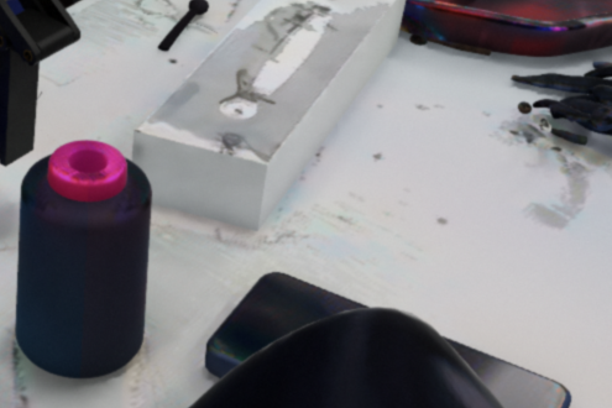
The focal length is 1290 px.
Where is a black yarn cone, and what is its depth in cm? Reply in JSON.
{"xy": [92, 199], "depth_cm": 57.1}
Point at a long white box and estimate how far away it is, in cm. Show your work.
Position in the image: (302, 83)
Edges: (216, 44), (332, 130)
Size in the image = √((332 - 216)² + (130 - 44)²) = 144 px
Actual size ≈ 8.9 cm
Distance = focal length · actual size / size in the image = 1290 · 8.9 / 144 = 79.7 cm
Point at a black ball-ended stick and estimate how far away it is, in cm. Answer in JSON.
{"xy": [194, 4], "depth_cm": 89.8}
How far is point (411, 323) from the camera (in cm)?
51.3
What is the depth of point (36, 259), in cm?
58.8
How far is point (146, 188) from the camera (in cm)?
58.7
